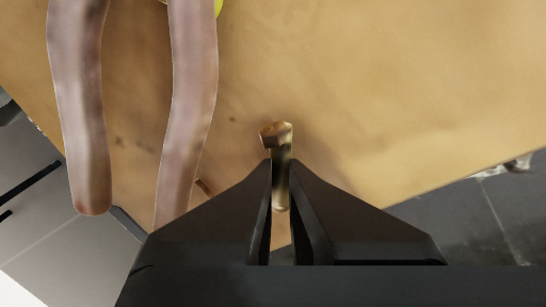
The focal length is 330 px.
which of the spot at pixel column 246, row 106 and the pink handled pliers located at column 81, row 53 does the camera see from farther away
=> The spot at pixel column 246, row 106 is the farther one.
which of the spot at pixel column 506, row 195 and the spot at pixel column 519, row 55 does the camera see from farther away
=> The spot at pixel column 506, row 195 is the farther one.
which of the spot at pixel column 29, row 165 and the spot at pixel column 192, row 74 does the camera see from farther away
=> The spot at pixel column 29, row 165 is the farther one.
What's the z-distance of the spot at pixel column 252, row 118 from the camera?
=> I'd say 0.141 metres.
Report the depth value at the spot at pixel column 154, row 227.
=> That's 0.143 metres.
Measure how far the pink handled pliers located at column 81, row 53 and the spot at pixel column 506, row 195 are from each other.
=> They're about 0.805 metres apart.
